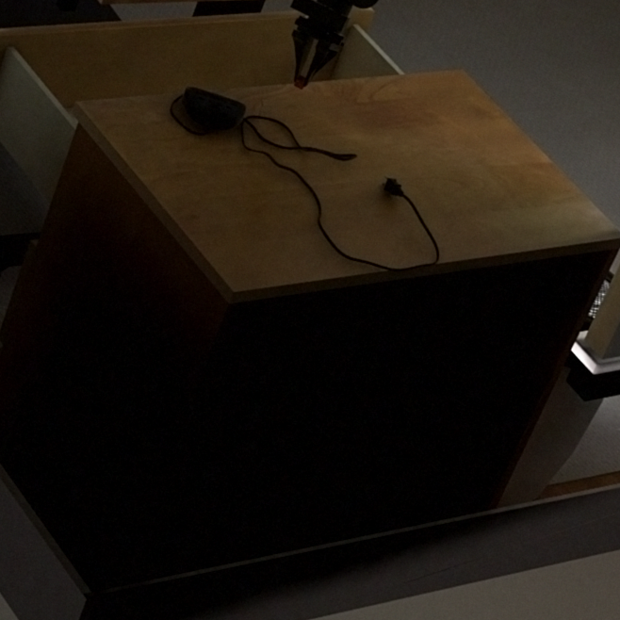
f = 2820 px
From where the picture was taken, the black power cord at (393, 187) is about 448 centimetres away.
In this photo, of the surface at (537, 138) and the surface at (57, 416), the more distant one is the surface at (537, 138).
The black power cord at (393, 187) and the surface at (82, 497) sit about 70 centimetres from each other.
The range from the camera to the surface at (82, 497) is 453 centimetres.
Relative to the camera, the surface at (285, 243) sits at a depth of 429 centimetres.
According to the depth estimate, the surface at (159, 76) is 486 centimetres from the camera.
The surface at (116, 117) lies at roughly 441 centimetres from the camera.
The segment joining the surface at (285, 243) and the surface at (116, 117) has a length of 36 centimetres.
